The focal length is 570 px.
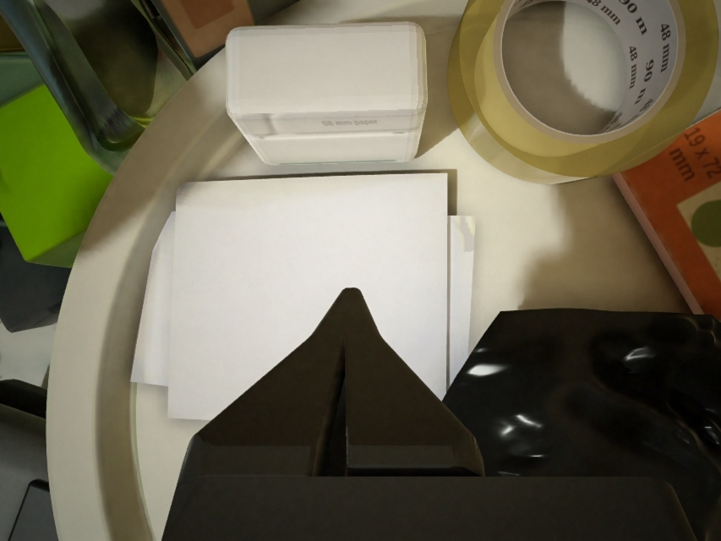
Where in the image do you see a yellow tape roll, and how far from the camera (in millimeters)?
(664, 58), 245 millimeters

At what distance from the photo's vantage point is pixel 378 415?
0.297 feet

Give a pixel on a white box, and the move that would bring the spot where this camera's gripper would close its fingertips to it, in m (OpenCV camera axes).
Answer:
(382, 107), offset (0.011, -0.072, 0.061)

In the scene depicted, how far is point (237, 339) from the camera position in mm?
278

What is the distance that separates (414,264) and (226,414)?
196 mm

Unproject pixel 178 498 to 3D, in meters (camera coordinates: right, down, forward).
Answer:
(-0.025, 0.031, 0.079)

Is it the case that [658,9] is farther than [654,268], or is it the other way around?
[654,268]

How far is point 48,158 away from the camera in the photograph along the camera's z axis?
2.053 ft

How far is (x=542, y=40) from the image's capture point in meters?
0.295

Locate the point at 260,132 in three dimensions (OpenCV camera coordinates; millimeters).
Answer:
(-41, -57, 237)

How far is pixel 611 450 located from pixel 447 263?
11.0cm

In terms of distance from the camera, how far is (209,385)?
277 mm

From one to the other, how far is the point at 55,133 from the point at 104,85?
1.254 ft

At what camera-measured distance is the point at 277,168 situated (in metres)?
0.293

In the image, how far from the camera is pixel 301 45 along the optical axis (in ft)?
0.725

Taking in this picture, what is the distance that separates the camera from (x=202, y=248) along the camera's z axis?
28.2 cm

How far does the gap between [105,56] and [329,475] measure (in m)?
0.284

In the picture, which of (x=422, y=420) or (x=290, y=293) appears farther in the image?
(x=290, y=293)

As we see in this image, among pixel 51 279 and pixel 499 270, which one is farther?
pixel 51 279
